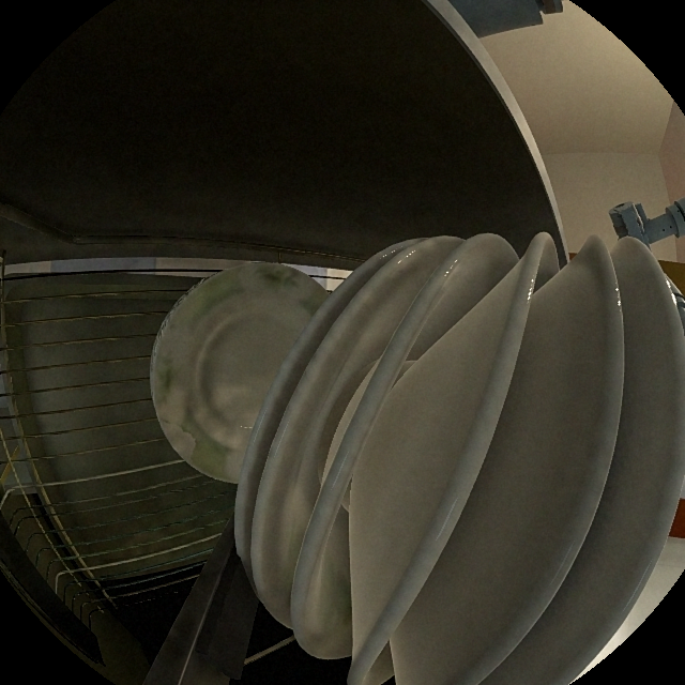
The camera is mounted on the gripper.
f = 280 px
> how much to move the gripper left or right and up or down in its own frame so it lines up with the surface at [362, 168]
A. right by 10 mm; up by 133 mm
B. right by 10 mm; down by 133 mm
A.
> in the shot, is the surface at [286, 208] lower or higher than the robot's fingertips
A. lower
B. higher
B.
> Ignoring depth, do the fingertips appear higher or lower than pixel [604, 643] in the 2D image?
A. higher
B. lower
A.
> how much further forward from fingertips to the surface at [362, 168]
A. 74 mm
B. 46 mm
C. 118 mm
B.
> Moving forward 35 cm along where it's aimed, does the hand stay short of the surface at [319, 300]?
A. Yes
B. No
B.
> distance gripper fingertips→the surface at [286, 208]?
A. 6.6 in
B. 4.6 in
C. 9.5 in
A.
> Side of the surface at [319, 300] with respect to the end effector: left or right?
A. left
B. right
A.
